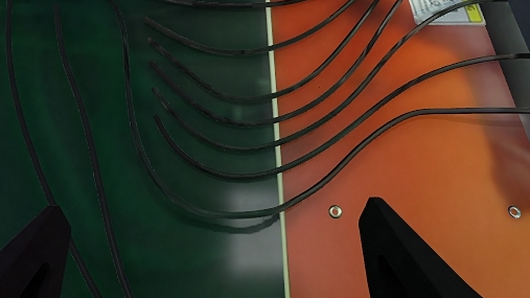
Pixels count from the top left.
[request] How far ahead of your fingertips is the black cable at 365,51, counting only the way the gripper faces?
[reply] About 14.7 cm.
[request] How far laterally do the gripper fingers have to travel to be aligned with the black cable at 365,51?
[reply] Right: 9.7 cm.
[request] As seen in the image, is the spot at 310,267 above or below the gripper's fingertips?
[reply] Below.
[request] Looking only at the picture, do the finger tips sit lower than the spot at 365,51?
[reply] Yes.
